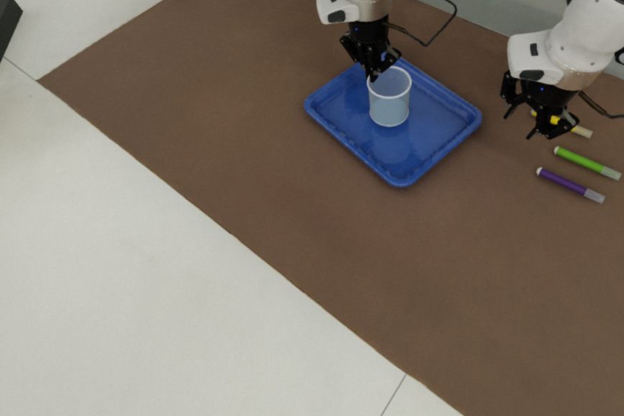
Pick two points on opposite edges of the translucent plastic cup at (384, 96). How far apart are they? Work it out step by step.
Real span: about 8.3 cm
Edge pixels: (369, 98), (409, 94)
Span in the image = sqrt((409 - 369)^2 + (98 - 94)^2) = 40 px
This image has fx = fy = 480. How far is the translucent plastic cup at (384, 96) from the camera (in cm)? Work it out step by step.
Distance from the camera = focal length * real span / span in the image = 480 * 8.3 / 40 = 99.6 cm
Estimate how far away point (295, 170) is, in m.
0.99
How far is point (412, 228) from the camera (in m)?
0.89
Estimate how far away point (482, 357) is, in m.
0.75
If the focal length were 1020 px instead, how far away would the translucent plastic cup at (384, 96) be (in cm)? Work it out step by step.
Distance from the camera = focal length * real span / span in the image = 1020 * 8.3 / 40 = 211.7 cm
